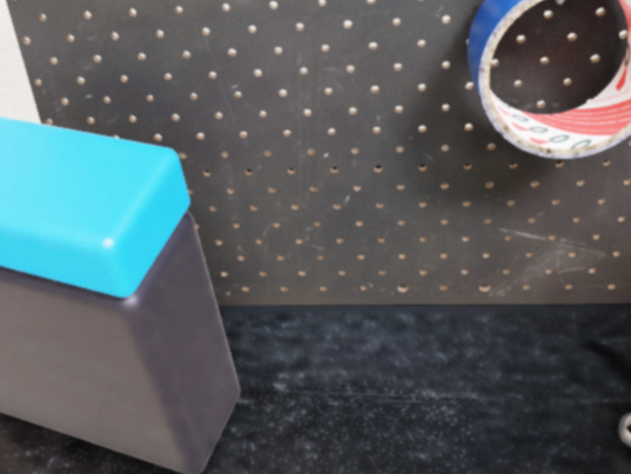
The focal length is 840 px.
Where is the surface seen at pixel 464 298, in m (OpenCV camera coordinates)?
(0.094, 0.039, 0.537)

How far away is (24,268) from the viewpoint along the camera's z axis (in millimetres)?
364

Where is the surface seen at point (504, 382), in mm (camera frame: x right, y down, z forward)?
(111, 85, 499)

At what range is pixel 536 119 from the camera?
43.2 cm

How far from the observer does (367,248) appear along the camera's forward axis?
0.520 m

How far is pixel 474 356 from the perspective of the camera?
20.20 inches

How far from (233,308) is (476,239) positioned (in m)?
0.164

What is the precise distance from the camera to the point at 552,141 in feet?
1.329

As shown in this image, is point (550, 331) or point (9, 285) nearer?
point (9, 285)

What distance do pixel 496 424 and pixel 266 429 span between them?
0.431 feet

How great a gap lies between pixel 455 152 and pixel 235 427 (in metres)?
0.204

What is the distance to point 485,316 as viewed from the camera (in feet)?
1.746

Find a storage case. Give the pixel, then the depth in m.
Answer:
(46,256), 0.349 m

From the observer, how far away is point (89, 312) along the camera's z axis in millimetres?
371

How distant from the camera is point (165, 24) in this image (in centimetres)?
44.2

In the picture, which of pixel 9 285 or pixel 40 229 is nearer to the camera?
pixel 40 229

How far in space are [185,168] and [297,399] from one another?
153mm

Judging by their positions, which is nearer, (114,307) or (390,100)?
(114,307)

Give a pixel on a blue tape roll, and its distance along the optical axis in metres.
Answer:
(605,125), 0.404 metres
